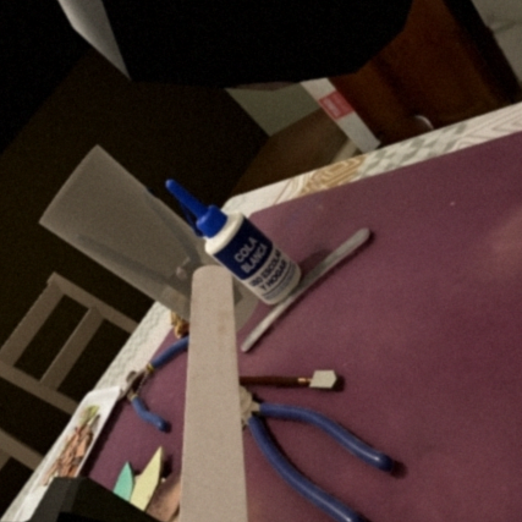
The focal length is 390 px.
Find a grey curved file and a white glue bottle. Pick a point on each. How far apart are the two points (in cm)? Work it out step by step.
Grey curved file: at (340, 253), depth ~ 39.5 cm
White glue bottle: at (258, 252), depth ~ 40.8 cm
Gap in the image plane ~ 8.1 cm
Depth gap = 40.8 - 39.5 = 1.3 cm
Total distance = sqrt(gap in the image plane**2 + depth gap**2) = sqrt(8.1**2 + 1.3**2) = 8.2 cm
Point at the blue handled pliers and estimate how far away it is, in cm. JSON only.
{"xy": [312, 495], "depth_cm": 24.6}
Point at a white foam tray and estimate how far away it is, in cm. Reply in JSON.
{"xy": [104, 400], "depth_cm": 70.4}
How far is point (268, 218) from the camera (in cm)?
61.9
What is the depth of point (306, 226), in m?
0.501
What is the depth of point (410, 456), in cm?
22.8
